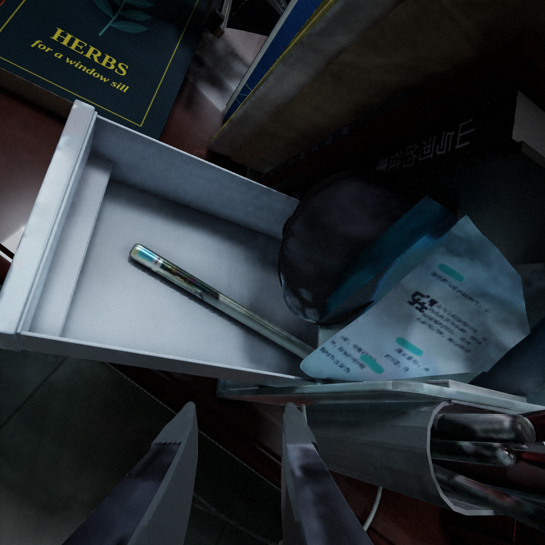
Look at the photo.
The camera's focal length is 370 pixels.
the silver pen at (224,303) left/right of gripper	Left
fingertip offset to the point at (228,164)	37 millimeters left / 24 millimeters up / 304 millimeters forward
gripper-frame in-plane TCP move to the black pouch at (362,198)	58 millimeters right / 31 millimeters up
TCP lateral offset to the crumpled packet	94 millimeters right
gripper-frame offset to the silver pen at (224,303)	22 millimeters left / 35 millimeters down / 129 millimeters forward
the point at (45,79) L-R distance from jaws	160 millimeters left
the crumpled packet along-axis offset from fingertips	78 millimeters
